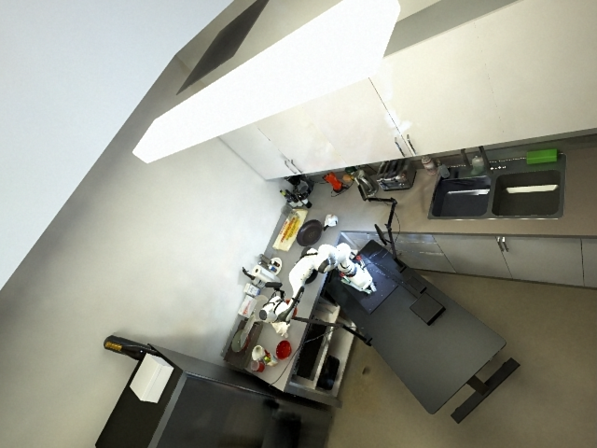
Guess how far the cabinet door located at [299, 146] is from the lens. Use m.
2.56m
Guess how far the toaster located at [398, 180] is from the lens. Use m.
2.65m
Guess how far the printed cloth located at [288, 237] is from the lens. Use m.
3.34m
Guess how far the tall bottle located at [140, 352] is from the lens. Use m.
2.13m
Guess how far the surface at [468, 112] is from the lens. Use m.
1.75m
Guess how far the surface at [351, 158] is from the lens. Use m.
2.47m
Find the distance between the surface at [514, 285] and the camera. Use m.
2.70m
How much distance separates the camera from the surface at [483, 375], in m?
2.50m
